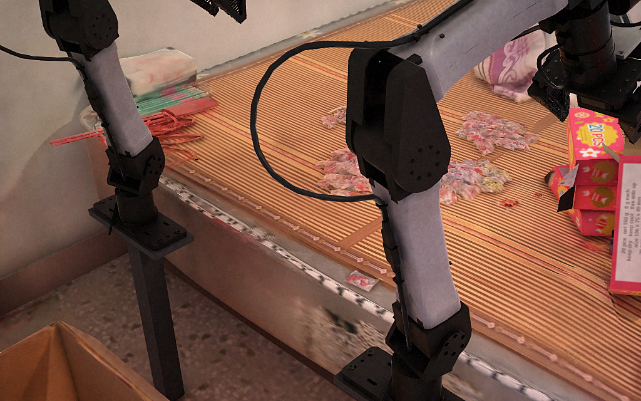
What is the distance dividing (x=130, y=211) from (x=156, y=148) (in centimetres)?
11.6

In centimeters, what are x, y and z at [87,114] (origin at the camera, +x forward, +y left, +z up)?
(167.1, 51.1, 18.9)

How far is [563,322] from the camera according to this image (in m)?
1.057

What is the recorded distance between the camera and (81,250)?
1.892 metres

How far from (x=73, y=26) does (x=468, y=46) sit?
2.055 feet

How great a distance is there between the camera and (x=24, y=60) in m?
1.629

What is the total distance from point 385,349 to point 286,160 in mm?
506

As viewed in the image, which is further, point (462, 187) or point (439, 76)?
point (462, 187)

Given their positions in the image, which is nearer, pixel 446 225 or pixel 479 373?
pixel 479 373

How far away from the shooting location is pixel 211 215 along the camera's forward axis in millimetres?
1340

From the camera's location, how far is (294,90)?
5.932 ft

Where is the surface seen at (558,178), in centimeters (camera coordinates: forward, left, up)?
(134.8, -42.0, 3.8)

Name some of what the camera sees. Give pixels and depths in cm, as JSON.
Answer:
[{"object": "small packet", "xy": [357, 280], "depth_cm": 116.0}]

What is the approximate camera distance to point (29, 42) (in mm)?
1623

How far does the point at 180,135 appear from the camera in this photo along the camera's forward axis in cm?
158.5

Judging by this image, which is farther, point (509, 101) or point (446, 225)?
point (509, 101)

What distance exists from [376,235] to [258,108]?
575 millimetres

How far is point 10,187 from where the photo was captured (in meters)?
1.708
